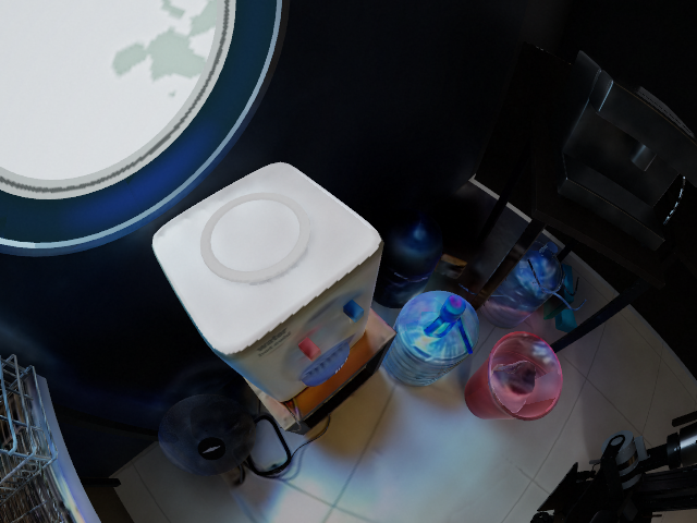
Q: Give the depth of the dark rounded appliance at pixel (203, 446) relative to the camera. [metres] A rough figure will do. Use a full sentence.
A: The z-distance from the camera to the dark rounded appliance at pixel (203, 446) is 0.68 m.
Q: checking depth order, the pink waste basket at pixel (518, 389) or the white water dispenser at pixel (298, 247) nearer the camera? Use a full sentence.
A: Looking at the pink waste basket at pixel (518, 389) and the white water dispenser at pixel (298, 247), the camera sits closer to the white water dispenser.
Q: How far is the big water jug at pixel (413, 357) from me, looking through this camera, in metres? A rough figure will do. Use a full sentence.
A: The camera is separated from the big water jug at pixel (413, 357) by 0.89 m.
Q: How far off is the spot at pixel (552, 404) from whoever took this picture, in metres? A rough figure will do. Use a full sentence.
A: The depth at the spot at pixel (552, 404) is 0.78 m.
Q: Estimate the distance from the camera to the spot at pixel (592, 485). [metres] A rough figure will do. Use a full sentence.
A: The camera sees the spot at pixel (592, 485) at a depth of 0.59 m.
